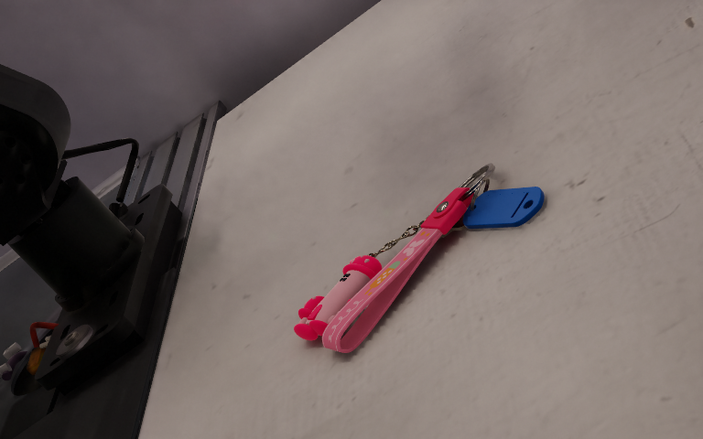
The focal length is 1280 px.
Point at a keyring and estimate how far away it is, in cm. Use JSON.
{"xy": [372, 285], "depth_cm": 59.8}
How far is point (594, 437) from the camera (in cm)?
42.6
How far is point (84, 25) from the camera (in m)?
1.08
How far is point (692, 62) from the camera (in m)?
0.59
